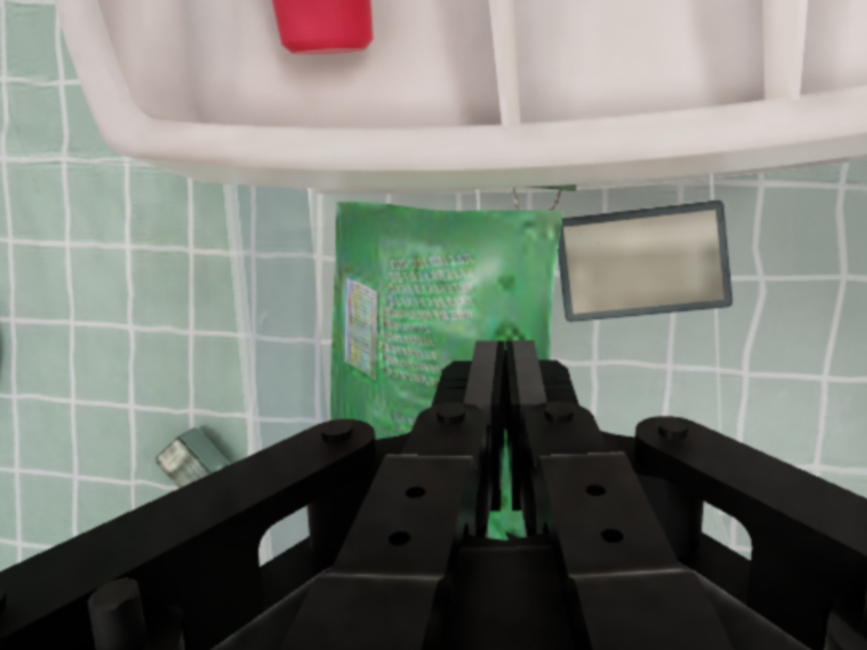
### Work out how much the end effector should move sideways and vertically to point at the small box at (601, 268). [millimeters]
30 millimetres right; 15 millimetres up

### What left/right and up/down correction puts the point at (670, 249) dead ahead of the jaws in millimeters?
51 millimetres right; 21 millimetres up

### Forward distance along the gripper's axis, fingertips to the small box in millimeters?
around 57 millimetres

